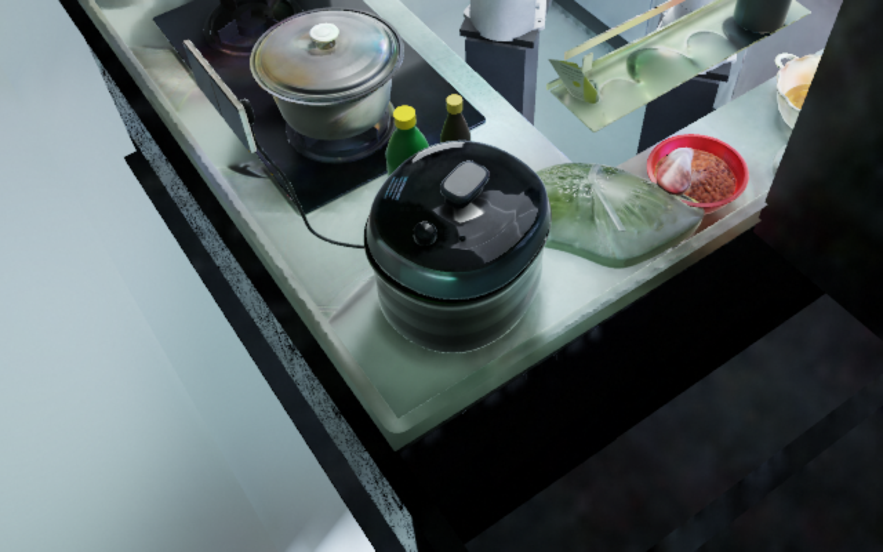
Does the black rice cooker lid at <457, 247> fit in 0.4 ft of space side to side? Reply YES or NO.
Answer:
NO
